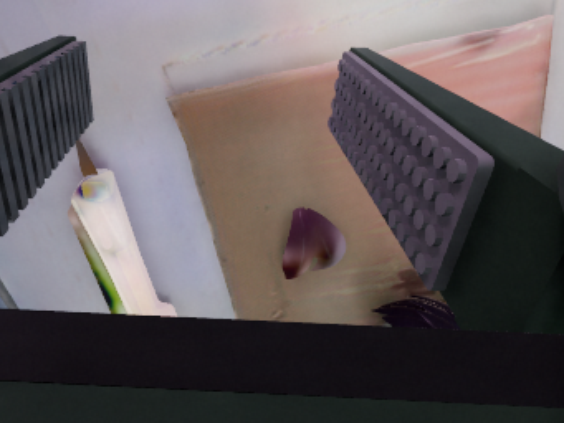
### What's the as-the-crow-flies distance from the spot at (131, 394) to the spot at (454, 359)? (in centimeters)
1.8 centimeters

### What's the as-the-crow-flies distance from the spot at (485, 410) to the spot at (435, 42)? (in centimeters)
20.9 centimeters

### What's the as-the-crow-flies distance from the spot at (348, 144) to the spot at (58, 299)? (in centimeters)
24.6 centimeters

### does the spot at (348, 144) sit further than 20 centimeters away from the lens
no

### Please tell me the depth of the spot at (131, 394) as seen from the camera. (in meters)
0.021 meters

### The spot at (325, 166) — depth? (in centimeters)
23.1 centimeters

